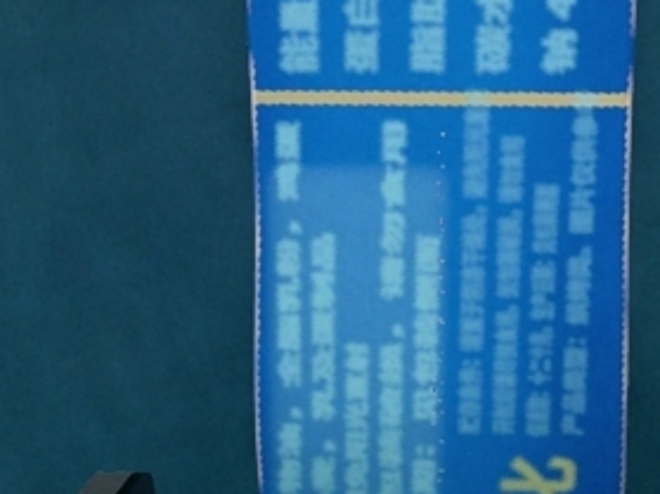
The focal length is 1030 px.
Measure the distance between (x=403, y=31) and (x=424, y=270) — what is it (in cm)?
3.0

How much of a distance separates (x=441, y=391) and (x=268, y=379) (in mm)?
22

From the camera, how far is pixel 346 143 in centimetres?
12.8

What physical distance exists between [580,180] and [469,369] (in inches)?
1.10

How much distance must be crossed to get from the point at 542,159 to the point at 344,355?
3.6cm

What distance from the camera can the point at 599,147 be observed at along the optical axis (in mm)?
124

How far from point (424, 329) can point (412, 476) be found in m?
0.02

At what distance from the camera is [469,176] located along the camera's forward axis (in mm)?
126

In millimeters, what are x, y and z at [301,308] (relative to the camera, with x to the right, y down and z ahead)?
(-4, 8, 133)

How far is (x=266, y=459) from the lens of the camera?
13.7 cm

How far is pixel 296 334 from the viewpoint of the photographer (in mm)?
133

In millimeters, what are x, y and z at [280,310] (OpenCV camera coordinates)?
(-6, 8, 133)

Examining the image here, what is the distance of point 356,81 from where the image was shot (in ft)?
0.41

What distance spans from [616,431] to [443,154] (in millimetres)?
42

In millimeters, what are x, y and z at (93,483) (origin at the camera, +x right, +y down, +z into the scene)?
(-31, 31, 140)

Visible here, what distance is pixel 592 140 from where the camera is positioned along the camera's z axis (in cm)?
12.4

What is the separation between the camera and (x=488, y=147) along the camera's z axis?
125mm

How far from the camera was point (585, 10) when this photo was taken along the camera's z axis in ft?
0.40
